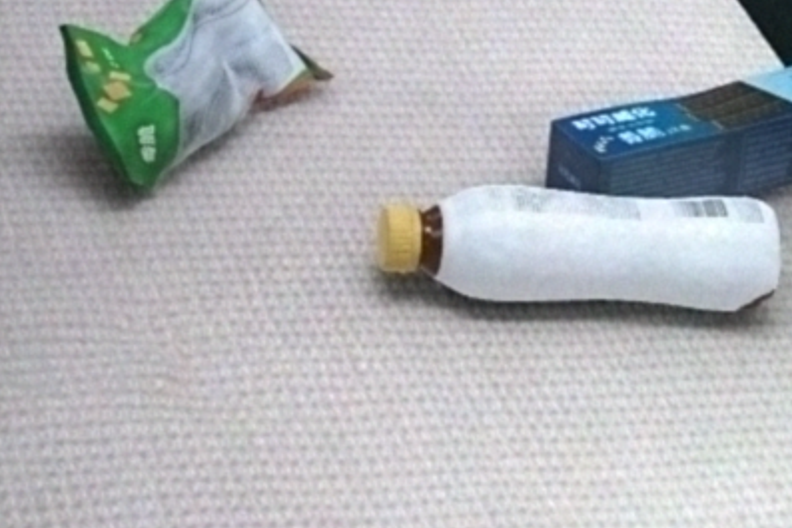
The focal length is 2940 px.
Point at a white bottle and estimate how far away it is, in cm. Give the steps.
Pixel: (473, 254)
Endpoints: (421, 239), (779, 255)
Span in the image = √((779 − 421)² + (255 − 239)²) = 358 px
Real span ≈ 19.6 cm
Depth = focal length × real span ÷ span in the image = 2940 × 19.6 ÷ 358 = 161.0 cm
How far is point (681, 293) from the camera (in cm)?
160.2
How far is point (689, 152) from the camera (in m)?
1.676
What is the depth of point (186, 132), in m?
1.597
